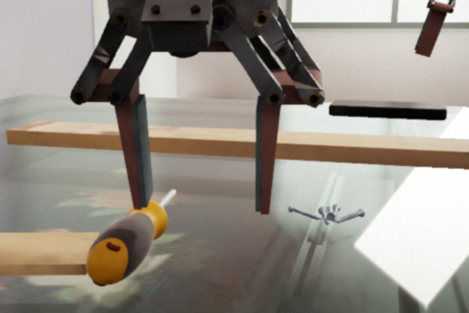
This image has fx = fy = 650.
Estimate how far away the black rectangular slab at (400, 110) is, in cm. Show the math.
True span: about 17.3 cm
Edges: (329, 107), (447, 112)
Span in the image = sqrt((447 - 329)^2 + (112 - 107)^2) = 118 px
Depth = focal length * true span / span in the image = 650 * 17.3 / 118 = 95.3 cm
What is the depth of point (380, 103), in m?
1.041
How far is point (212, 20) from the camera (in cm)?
29.3
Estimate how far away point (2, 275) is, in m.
0.390
